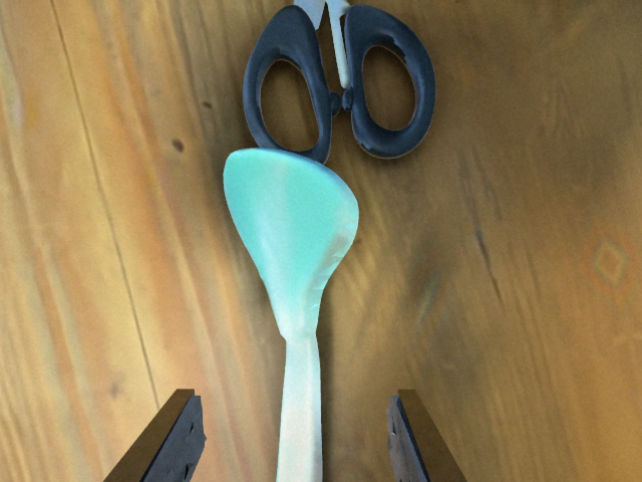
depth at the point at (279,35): 0.11 m
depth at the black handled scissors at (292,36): 0.11 m
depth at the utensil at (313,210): 0.10 m
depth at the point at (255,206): 0.10 m
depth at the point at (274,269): 0.10 m
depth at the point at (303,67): 0.12 m
